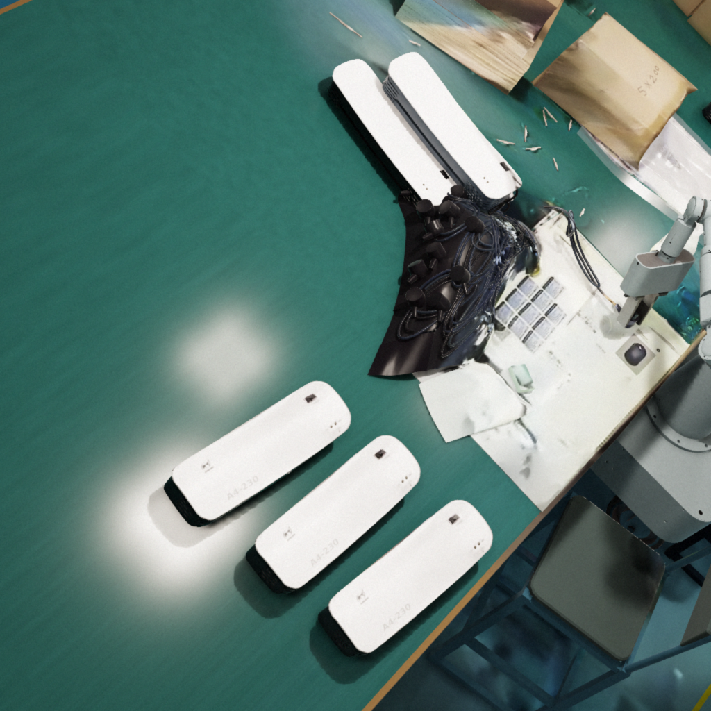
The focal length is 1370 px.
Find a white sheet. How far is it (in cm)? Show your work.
Location: (482, 394)
Edges: (464, 366), (490, 428)
Size in pixels = √((490 - 464)² + (428 - 366)²) = 67 px
Actual size ≈ 14.1 cm
Distance from the camera = focal length · actual size / size in pixels = 1370 · 14.1 / 67 = 288.3 cm
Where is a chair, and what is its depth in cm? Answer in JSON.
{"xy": [597, 605], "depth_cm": 298.9}
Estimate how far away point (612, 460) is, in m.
3.46
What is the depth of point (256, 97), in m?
2.90
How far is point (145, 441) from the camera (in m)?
2.38
